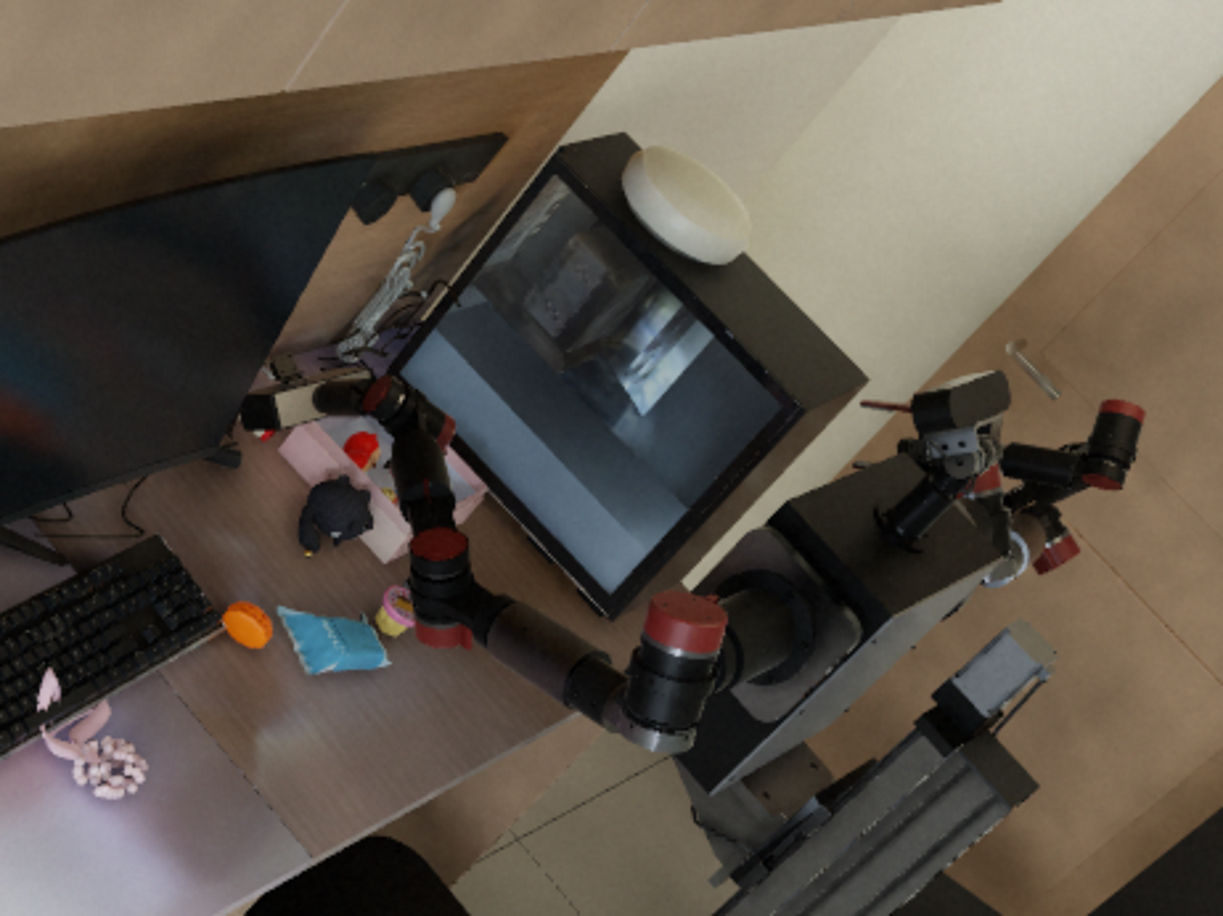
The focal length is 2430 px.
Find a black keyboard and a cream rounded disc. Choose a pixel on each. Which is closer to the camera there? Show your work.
Black keyboard: at (123, 599), depth ≈ 261.8 cm
Cream rounded disc: at (665, 207), depth ≈ 297.0 cm
Compare the depths: 261.8 < 297.0
Answer: black keyboard
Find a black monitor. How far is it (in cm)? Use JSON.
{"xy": [178, 326], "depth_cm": 248.3}
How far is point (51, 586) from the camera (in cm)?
261.0
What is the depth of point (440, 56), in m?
1.855
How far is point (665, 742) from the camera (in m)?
2.282
